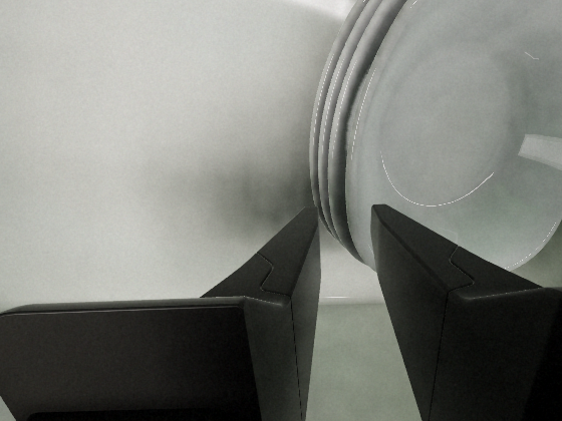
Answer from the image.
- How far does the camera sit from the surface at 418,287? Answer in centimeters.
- The surface at 418,287 sits about 7.0 cm away.
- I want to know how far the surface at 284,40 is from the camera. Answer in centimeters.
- The depth is 15.3 cm.
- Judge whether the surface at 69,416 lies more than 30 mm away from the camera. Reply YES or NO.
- YES.
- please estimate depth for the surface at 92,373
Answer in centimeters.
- Approximately 4.2 cm.
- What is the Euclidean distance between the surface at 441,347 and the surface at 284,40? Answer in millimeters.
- Just about 133 mm.
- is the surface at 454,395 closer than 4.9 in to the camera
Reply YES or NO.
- YES.
